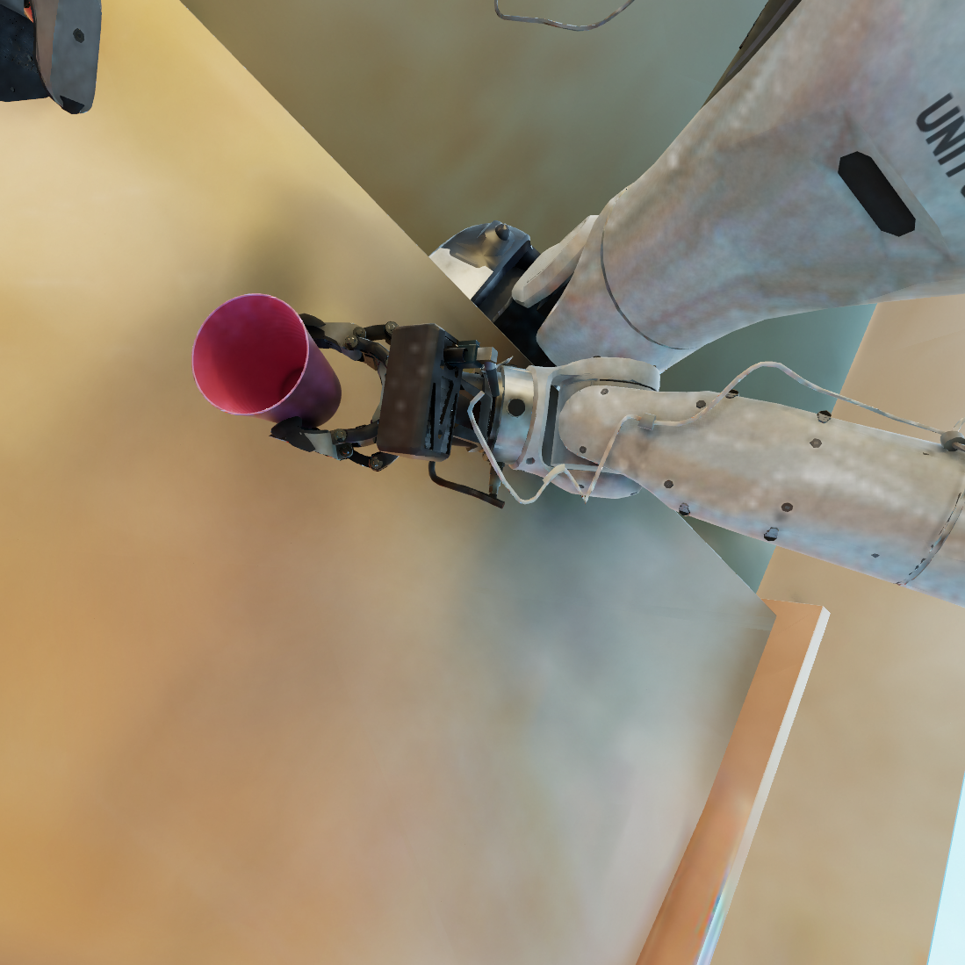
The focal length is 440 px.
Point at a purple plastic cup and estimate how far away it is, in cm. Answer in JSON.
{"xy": [260, 364], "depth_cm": 32.8}
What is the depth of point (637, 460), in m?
0.292
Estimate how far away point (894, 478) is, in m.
0.229
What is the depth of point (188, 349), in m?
0.514
